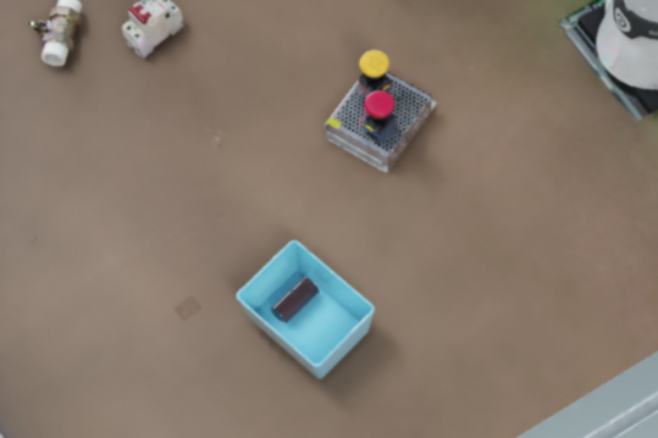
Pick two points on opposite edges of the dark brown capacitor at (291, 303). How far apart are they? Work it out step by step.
True size ~ 6.5 cm
Edge pixels: (277, 318), (313, 282)
Size in the image = sqrt((313 - 277)**2 + (318 - 282)**2) = 51 px
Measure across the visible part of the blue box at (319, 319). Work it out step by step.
True size ~ 14.9 cm
Edge pixels: (262, 269), (351, 347)
Size in the image = sqrt((351 - 262)**2 + (347 - 269)**2) = 118 px
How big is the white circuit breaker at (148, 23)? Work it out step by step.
True size ~ 8.2 cm
Edge pixels: (127, 40), (173, 3)
Size in the image = sqrt((173 - 127)**2 + (40 - 3)**2) = 59 px
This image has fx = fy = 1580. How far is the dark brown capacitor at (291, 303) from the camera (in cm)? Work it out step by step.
Distance from the camera = focal length * true size / size in the image = 1580 * 6.5 / 51 = 201.4 cm
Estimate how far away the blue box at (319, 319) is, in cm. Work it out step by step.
Distance from the camera = focal length * true size / size in the image = 1580 * 14.9 / 118 = 199.5 cm
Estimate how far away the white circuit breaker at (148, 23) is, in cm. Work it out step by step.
Distance from the camera = focal length * true size / size in the image = 1580 * 8.2 / 59 = 219.6 cm
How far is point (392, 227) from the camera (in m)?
2.08
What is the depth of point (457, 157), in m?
2.12
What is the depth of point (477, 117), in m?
2.15
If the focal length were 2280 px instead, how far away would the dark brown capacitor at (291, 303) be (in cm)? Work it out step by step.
Distance from the camera = focal length * true size / size in the image = 2280 * 6.5 / 51 = 290.6 cm
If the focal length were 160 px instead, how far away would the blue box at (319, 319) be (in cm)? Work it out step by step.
Distance from the camera = focal length * true size / size in the image = 160 * 14.9 / 118 = 20.2 cm
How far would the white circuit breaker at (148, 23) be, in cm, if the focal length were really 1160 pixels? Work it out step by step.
Distance from the camera = focal length * true size / size in the image = 1160 * 8.2 / 59 = 161.2 cm
